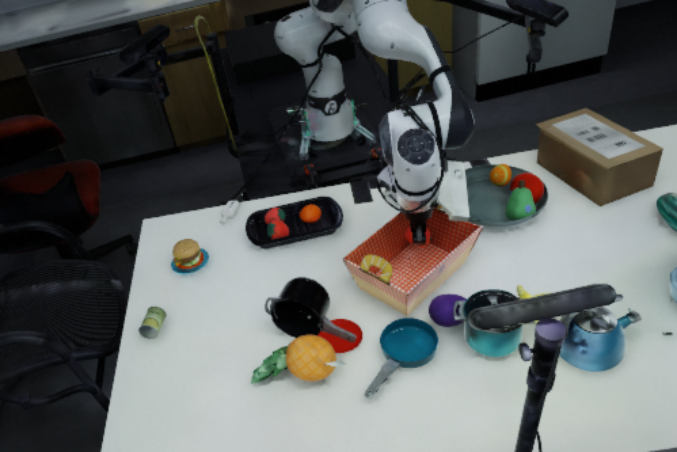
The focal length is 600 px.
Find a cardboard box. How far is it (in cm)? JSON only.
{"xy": [596, 158], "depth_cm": 141.6}
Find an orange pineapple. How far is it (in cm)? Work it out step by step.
Pixel: (301, 353)
Opposite edges: (296, 338), (298, 378)
Apparent size = √((298 - 296)² + (378 - 338)²) = 40 px
Physical size ≈ 7.7 cm
Distance from the camera = focal length × physical size / apparent size = 600 × 7.7 / 40 = 115.5 cm
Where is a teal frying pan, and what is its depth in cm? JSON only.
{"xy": [403, 342], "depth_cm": 122.9}
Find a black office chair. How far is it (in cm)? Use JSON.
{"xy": [73, 327], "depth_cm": 188.3}
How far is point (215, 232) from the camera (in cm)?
163.5
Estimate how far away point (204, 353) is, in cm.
130.2
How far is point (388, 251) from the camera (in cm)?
140.3
